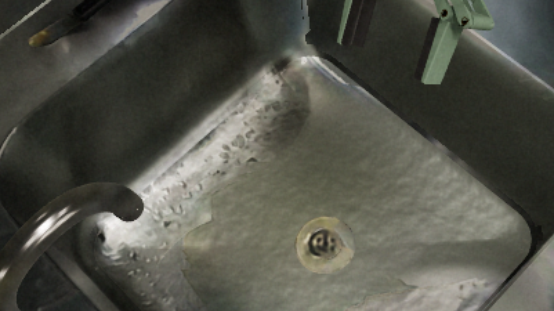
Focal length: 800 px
sensor-to-silver sink tap spout at (50, 220) distance - 623 mm
the spot at pixel (178, 256) distance from lens - 1117 mm
sensor-to-spot at pixel (412, 0) distance - 964 mm
the spot at pixel (444, 104) depth - 1071 mm
depth of the spot at pixel (478, 225) - 1083 mm
